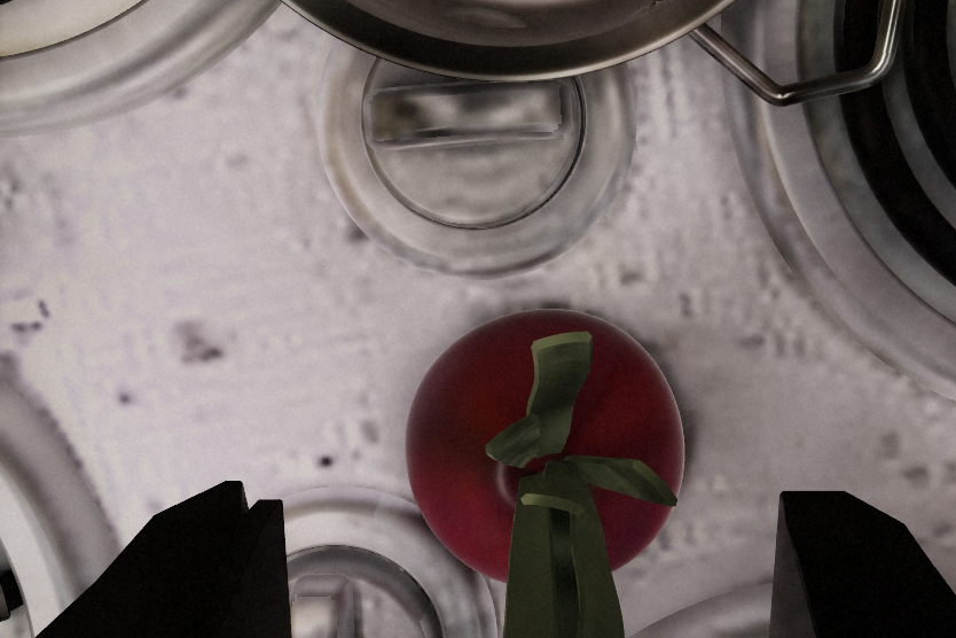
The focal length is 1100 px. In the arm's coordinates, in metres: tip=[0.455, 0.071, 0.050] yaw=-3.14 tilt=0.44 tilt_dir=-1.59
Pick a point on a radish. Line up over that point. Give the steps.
Radish: pixel (576, 423)
Spot straight below the gripper: (543, 457)
Error right in the picture ≈ 0.005 m
Error up in the picture ≈ 0.005 m
Picture right, in the arm's axes = (cos(yaw), sin(yaw)) = (cos(-3.14), sin(-3.14)) = (-1.000, -0.002)
Picture up, in the arm's axes = (-sin(yaw), cos(yaw)) = (0.002, -1.000)
Move = error right · picture right + error up · picture up = 0.005 · (-1.000, -0.002) + 0.005 · (0.002, -1.000) = (-0.005, -0.005) m
New position = tip + move = (0.455, 0.071) + (-0.005, -0.005) = (0.450, 0.066) m
Distance to move = √((-0.005)² + (-0.005)²) = 0.007 m
Lined up to begin with (within 0.02 m)? 0.007 < 0.02, so yes
